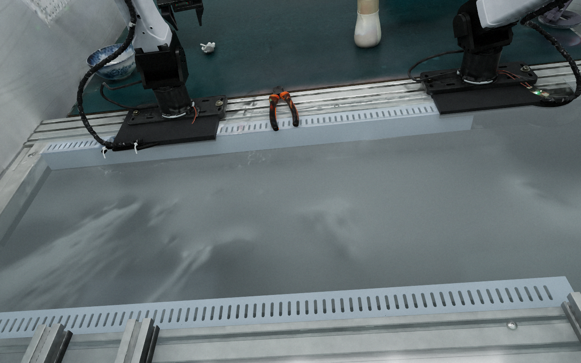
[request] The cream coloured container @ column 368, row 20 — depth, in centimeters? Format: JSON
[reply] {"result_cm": 87.0}
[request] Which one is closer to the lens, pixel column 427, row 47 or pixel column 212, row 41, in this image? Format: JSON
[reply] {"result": "pixel column 427, row 47"}
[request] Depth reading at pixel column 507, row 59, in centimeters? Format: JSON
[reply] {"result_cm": 80.5}
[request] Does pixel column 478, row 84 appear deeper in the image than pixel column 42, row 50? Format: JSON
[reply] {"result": false}
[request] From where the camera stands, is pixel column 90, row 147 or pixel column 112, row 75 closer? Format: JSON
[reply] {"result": "pixel column 90, row 147"}
